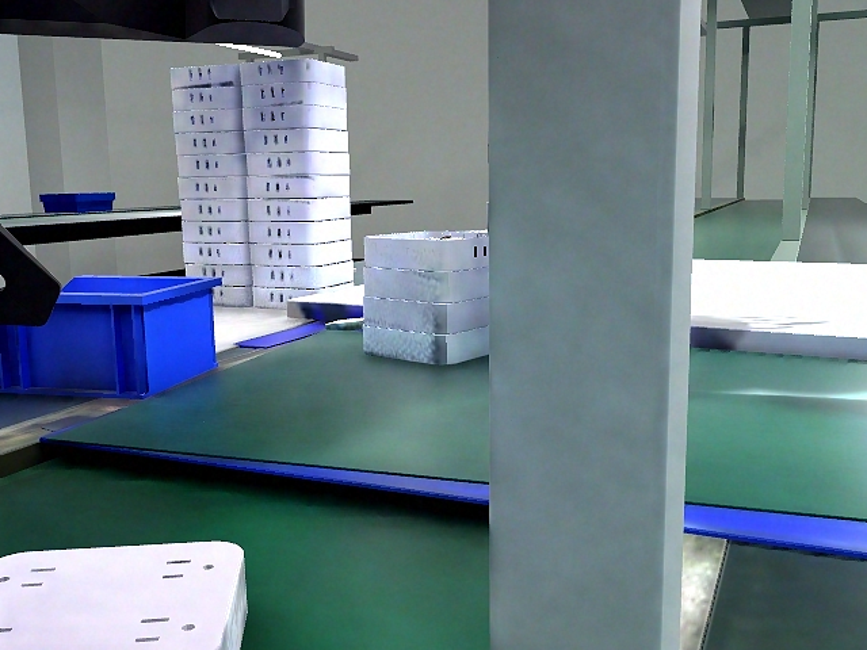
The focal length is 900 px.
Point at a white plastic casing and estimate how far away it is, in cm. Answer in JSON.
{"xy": [286, 257], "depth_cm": 102.4}
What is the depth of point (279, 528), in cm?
42.4
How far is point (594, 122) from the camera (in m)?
0.18
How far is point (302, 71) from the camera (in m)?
0.98
